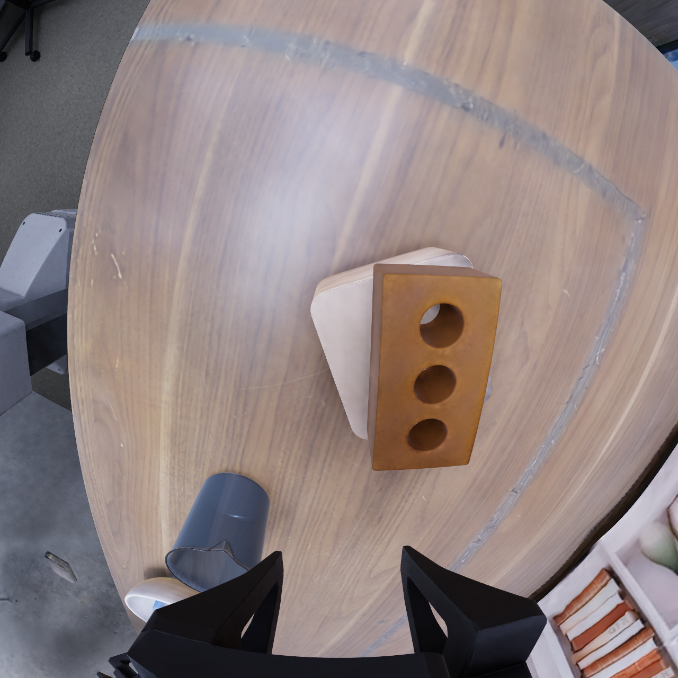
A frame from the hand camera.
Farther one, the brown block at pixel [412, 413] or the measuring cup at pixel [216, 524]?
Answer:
The measuring cup.
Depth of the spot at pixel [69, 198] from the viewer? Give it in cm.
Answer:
95.6 centimetres.
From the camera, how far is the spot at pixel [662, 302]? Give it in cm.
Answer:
22.9 centimetres.
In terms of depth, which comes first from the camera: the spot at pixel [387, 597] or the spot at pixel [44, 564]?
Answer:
The spot at pixel [387, 597].
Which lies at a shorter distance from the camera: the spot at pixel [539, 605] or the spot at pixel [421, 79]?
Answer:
The spot at pixel [421, 79].
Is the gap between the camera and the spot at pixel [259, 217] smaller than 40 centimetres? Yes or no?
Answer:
Yes.
